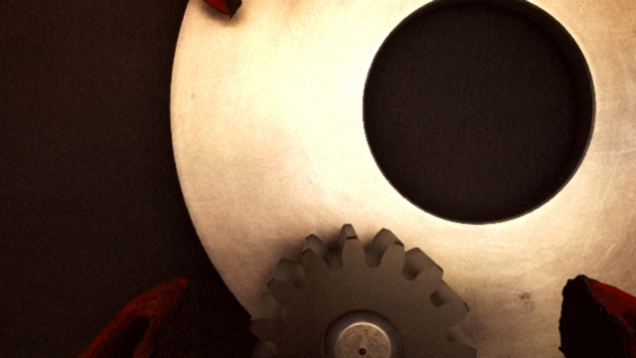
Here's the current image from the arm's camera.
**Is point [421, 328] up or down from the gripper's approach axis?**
down

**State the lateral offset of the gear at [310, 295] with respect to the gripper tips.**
left 1.0 centimetres

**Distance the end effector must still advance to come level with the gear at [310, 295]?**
approximately 1.9 centimetres

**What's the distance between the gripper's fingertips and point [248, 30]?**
approximately 7.6 centimetres

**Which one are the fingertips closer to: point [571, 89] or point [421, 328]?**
point [421, 328]

